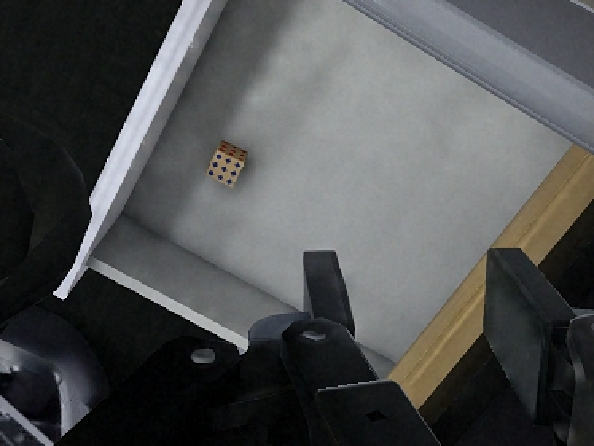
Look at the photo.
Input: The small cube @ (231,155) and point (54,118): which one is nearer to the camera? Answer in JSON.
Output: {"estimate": "small cube @ (231,155)"}
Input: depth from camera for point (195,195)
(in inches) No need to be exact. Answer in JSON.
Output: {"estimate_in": 29}
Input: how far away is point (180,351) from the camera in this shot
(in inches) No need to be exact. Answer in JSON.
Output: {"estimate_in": 5}
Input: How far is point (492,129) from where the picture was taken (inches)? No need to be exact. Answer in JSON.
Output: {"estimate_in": 27}
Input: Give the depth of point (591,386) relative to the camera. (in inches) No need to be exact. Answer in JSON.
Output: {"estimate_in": 4}
